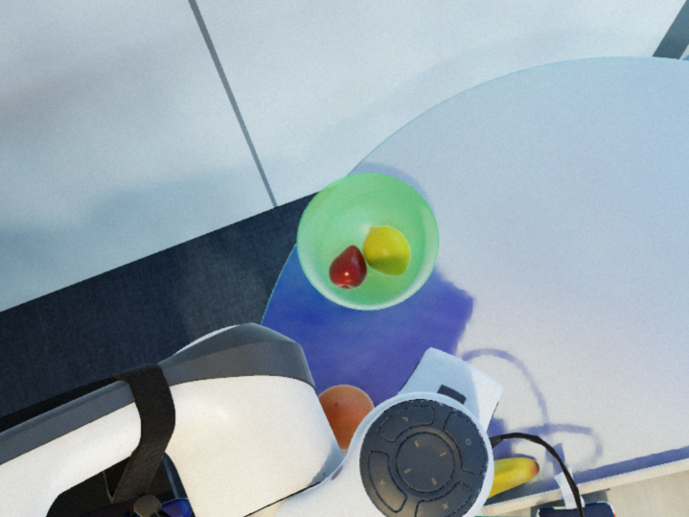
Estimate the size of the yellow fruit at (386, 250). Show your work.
True size ≈ 5.6 cm
Edges: (386, 225), (386, 276)
Size in the image = 276 - 225 = 51 px
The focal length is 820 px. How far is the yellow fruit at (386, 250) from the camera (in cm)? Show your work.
Distance = focal length · true size / size in the image = 820 · 5.6 / 51 = 90.0 cm
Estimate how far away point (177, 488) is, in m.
1.93
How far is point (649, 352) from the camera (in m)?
0.93
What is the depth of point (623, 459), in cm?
90.8
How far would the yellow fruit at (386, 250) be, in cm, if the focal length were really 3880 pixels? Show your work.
Distance = focal length · true size / size in the image = 3880 · 5.6 / 51 = 426.0 cm
